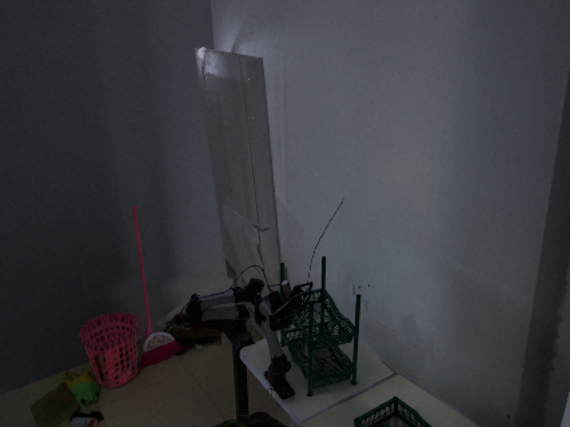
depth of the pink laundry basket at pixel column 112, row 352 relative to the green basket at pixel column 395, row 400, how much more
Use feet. My estimate is 3.4ft.
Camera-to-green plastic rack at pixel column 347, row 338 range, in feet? About 7.4ft.
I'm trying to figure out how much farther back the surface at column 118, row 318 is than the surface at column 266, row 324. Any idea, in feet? The surface at column 118, row 318 is 3.6ft farther back.
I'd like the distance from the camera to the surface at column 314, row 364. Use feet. It's 7.9ft away.
